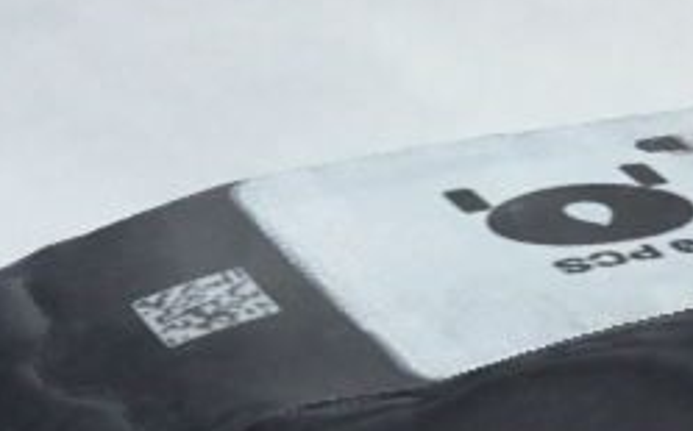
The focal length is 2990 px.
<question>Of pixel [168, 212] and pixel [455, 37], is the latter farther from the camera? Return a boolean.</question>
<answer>true</answer>
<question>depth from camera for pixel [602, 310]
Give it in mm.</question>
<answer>287 millimeters</answer>
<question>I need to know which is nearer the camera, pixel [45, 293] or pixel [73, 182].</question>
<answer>pixel [45, 293]</answer>
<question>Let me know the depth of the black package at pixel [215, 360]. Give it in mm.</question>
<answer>288 millimeters</answer>
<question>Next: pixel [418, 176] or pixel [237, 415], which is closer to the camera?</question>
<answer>pixel [237, 415]</answer>
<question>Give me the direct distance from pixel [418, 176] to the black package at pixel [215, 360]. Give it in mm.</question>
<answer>45 millimeters</answer>
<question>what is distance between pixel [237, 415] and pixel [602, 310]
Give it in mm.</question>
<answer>37 millimeters</answer>
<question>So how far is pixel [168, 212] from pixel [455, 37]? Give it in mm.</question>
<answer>174 millimeters</answer>
